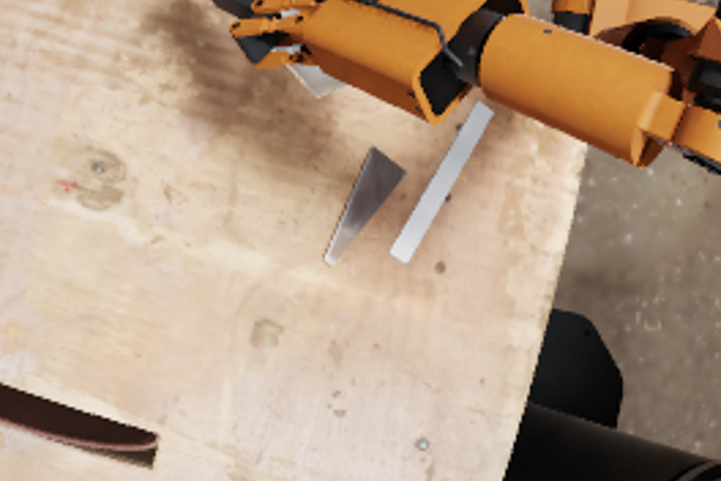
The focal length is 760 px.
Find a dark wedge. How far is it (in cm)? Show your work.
Position in the image: (375, 192)
Endpoints: (322, 259), (389, 158)
Span in pixels = sqrt((389 - 322)**2 + (259 - 158)**2) = 121 px
Real span ~ 11.9 cm
Distance from the camera = focal length * real span / span in pixels = 760 * 11.9 / 121 = 74.7 cm
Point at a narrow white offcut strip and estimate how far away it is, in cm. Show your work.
Position in the image: (449, 170)
Endpoints: (397, 259), (485, 106)
Span in pixels = sqrt((485 - 397)**2 + (259 - 106)**2) = 177 px
Real span ~ 18.6 cm
Distance from the camera = focal length * real span / span in pixels = 760 * 18.6 / 177 = 79.9 cm
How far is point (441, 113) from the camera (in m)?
0.356
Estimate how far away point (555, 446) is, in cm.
84.3
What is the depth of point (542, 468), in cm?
83.6
